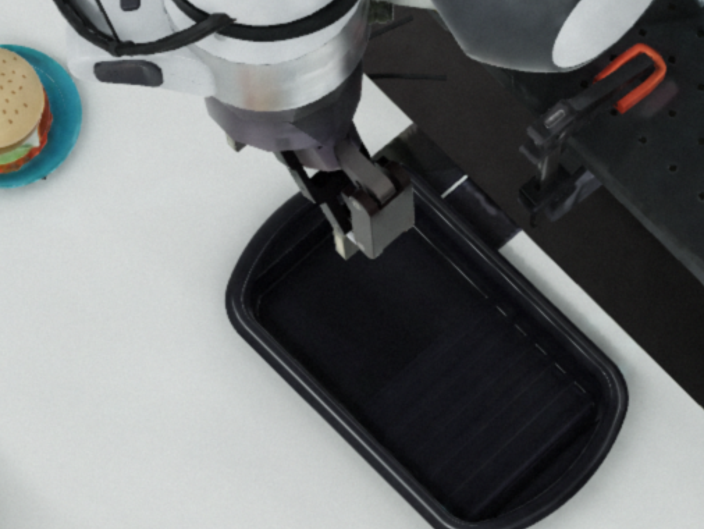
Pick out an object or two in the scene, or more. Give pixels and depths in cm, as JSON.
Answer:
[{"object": "black baking tray", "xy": [448, 320], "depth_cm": 217.3}, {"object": "toy hamburger", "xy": [0, 91], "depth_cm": 215.7}]

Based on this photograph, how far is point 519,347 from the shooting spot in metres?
2.17

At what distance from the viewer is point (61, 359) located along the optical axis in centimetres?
216.5

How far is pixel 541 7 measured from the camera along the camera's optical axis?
1.37 m

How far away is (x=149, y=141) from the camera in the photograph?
2218 millimetres

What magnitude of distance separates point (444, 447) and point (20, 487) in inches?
10.31

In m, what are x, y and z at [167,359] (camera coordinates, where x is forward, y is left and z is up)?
(2.166, 0.115, -0.059)

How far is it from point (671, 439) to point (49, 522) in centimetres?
38.6

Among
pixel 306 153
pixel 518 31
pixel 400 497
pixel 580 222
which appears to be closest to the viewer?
pixel 518 31

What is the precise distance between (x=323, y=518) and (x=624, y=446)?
0.19 meters

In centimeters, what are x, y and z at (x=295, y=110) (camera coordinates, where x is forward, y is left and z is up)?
(151.3, 2.4, 6.7)

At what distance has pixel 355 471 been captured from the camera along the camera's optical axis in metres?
2.14

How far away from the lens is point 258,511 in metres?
2.13

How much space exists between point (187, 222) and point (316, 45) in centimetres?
75.1

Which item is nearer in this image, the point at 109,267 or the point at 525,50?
the point at 525,50

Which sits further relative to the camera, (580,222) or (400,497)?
(580,222)

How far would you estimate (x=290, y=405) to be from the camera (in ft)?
7.07

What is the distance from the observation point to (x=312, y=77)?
4.850ft
